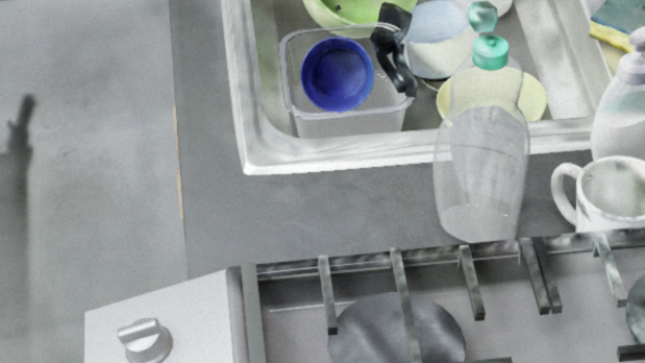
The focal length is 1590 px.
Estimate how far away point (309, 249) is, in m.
1.48
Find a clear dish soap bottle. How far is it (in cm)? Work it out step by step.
Location: (484, 165)
Endpoints: (437, 132), (530, 145)
Size in the image = sqrt((530 - 437)^2 + (145 - 132)^2) = 94 px
Real size: about 8.3 cm
Distance = focal length * real size / size in the image = 1590 * 8.3 / 94 = 140.4 cm
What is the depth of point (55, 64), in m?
3.02
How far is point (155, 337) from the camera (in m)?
1.30
